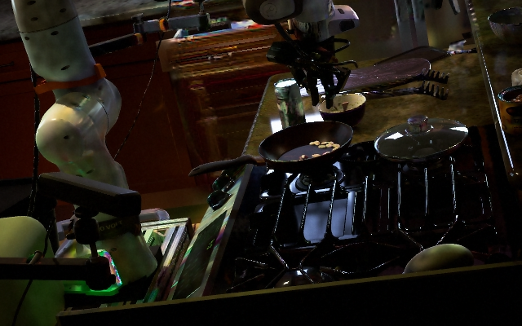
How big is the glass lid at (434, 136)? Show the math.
Real span ≈ 19.1 cm
Opposite edges: (374, 141), (468, 134)
Span in the image = √((468 − 374)² + (141 − 134)²) = 94 px
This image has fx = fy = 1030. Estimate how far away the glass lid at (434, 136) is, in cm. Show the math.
Depth = focal length × real span / span in the image = 1030 × 19.1 / 94 = 209.3 cm
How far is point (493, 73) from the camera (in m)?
2.06
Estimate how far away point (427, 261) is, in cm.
121.0
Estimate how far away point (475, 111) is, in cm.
235.6
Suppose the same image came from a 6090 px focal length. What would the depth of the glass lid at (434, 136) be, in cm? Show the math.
Depth = focal length × real span / span in the image = 6090 × 19.1 / 94 = 1237.4 cm
